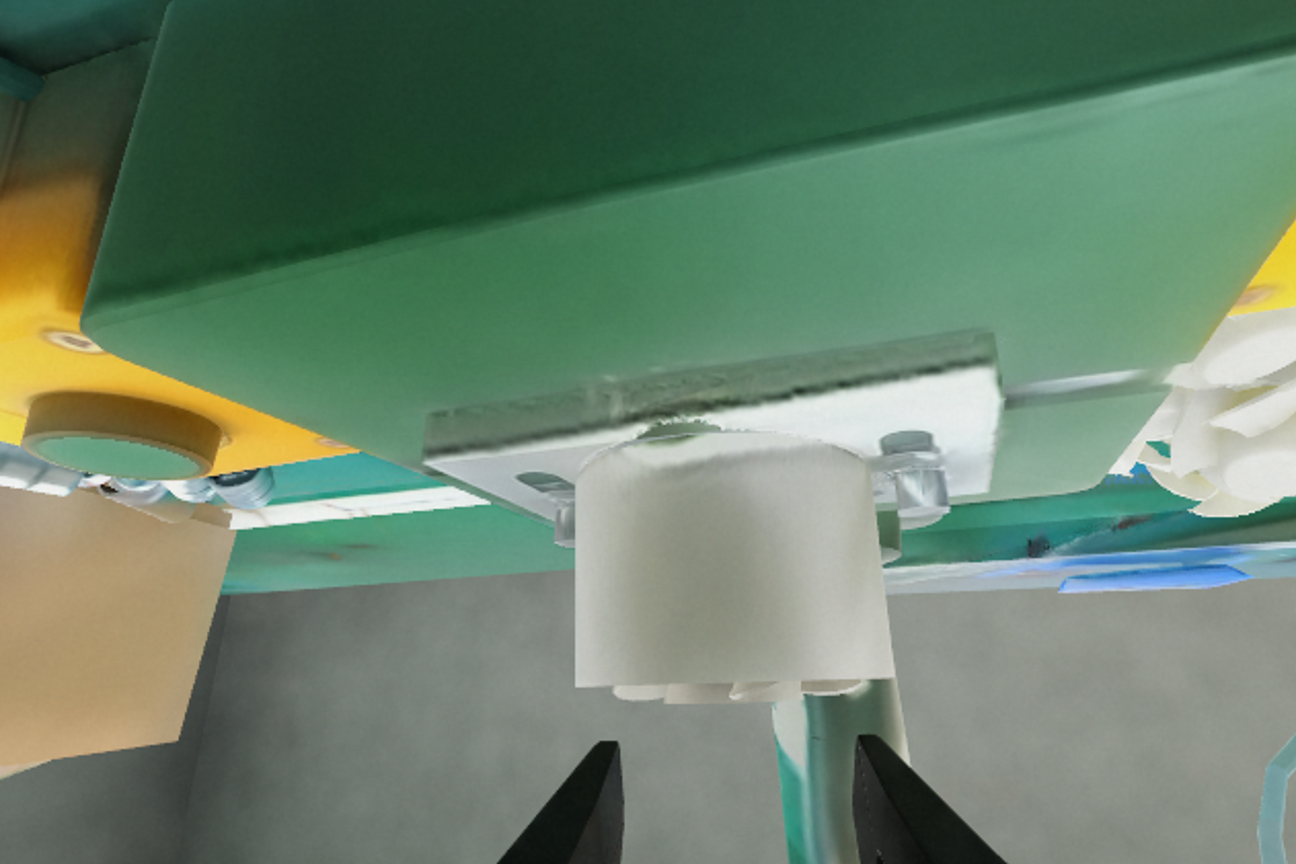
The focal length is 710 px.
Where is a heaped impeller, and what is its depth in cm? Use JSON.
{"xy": [1264, 446], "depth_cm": 18.0}
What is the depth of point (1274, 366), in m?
0.172
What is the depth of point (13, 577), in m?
0.313
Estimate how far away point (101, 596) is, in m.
0.352
